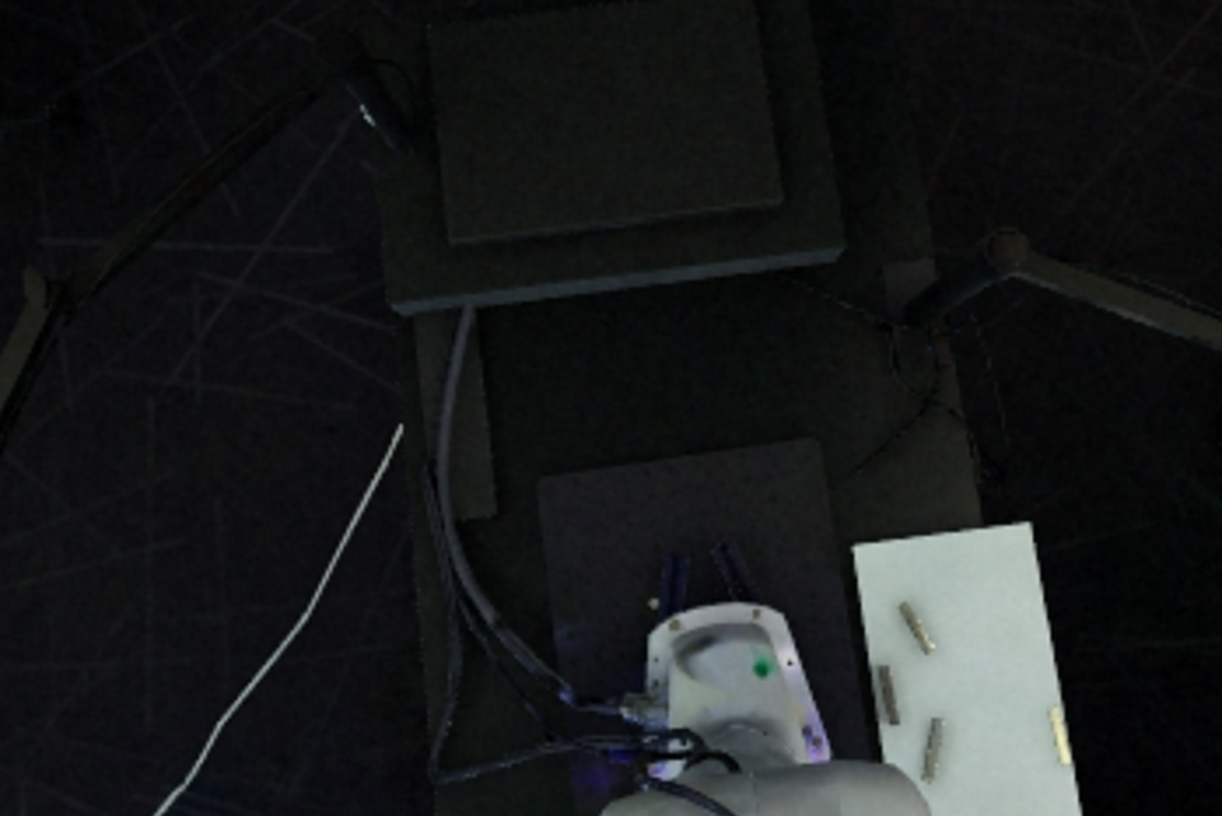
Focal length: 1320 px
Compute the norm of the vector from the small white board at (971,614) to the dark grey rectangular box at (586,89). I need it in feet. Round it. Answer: 2 feet.
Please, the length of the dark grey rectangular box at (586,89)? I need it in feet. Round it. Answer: 1 foot.
